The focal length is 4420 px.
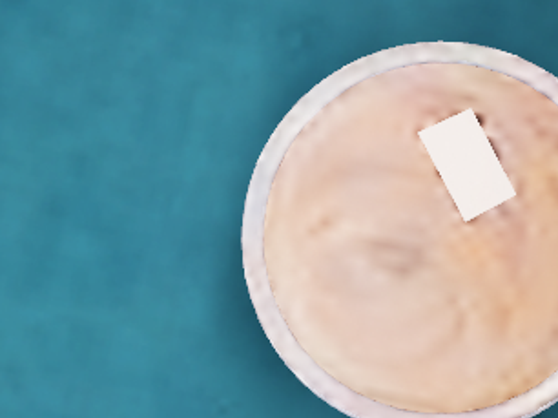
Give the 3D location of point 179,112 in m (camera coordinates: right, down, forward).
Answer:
(-0.023, -0.023, 1.035)

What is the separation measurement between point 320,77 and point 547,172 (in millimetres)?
76

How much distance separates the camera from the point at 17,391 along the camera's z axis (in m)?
1.02

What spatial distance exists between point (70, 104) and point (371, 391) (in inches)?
4.43

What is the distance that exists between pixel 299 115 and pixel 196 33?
0.200 feet

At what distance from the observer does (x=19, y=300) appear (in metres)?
1.03

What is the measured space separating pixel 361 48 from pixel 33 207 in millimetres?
85

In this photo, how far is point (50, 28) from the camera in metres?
1.04

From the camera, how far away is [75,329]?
102.7 cm

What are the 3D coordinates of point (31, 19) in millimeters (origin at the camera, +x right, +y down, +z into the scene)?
(-58, -45, 1040)

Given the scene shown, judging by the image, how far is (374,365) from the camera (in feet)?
3.20

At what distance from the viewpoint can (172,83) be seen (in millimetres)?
1036

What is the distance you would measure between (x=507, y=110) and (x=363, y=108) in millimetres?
32

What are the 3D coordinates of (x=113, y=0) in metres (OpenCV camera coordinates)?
(-0.039, -0.049, 1.040)

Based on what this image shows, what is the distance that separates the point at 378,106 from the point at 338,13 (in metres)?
0.06

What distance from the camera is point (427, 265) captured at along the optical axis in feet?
3.21

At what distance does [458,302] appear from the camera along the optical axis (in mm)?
978

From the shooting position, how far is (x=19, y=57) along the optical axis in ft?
3.41
